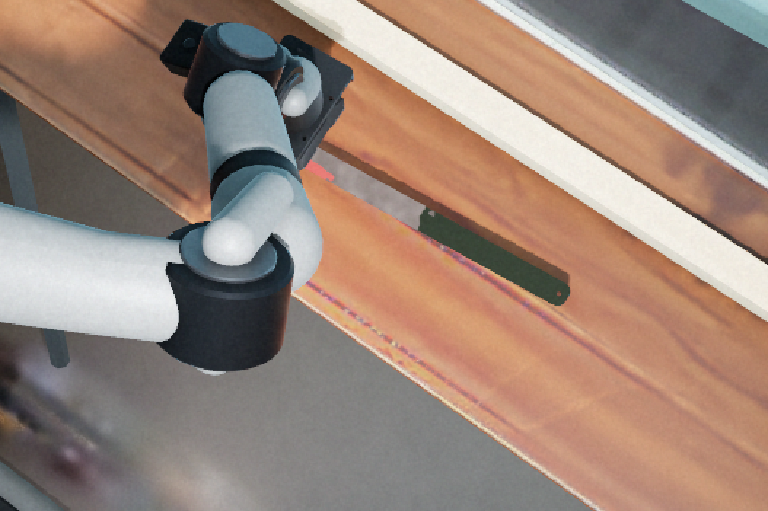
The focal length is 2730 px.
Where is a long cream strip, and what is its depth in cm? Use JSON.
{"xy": [427, 69], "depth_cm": 230.1}
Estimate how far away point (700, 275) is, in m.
2.23
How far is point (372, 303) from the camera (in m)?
2.25
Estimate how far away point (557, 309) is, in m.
2.24
